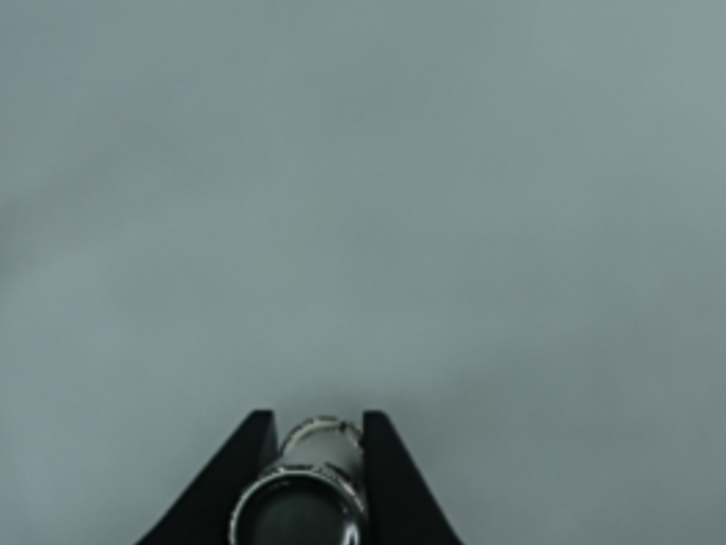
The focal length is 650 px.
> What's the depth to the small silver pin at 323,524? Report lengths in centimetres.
Roughly 5.4 cm
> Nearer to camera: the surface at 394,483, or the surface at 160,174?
The surface at 394,483
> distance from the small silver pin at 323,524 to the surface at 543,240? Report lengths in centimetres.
Roughly 9.5 cm
